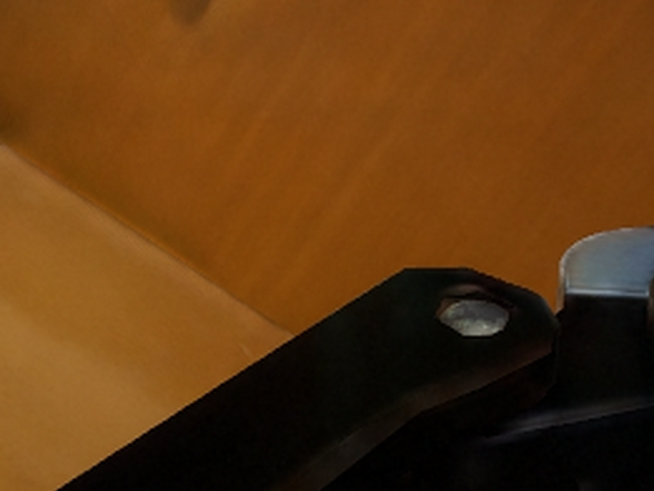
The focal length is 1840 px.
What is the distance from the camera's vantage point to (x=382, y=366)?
0.377ft

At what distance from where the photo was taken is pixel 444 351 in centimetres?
11.7

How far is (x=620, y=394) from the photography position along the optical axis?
12.2 centimetres

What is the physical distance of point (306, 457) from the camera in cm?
10.6

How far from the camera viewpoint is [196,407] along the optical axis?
11.1 centimetres

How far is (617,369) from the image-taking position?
125mm
